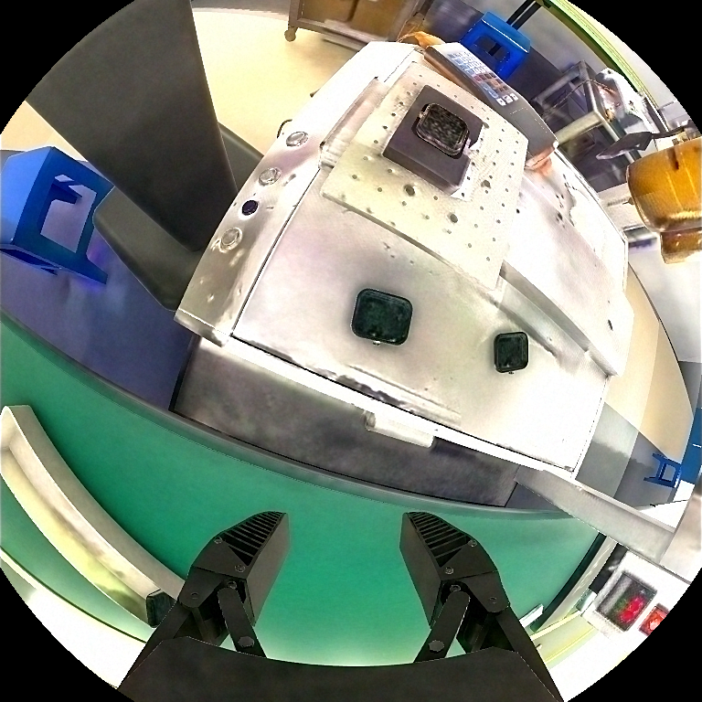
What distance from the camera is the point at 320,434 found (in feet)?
1.07

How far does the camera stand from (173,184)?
0.32m

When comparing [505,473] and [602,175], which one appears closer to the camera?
[505,473]

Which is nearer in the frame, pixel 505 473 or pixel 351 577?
pixel 351 577

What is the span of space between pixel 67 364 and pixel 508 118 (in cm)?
49.3

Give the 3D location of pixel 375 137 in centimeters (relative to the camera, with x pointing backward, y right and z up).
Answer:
(-17.0, 1.8, 15.9)

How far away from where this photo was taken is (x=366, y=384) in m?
0.22

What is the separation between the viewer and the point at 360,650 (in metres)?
0.21

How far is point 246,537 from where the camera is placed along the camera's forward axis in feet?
0.32

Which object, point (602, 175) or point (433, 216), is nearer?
point (433, 216)

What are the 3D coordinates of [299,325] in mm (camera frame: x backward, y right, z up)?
(-210, -39, 19)

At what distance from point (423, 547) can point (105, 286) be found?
114.8cm

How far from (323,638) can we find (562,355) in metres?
0.43

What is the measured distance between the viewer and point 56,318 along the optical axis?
0.67 metres

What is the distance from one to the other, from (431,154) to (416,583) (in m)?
0.26

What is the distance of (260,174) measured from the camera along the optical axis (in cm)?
21.5

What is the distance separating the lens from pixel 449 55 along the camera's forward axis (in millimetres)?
195
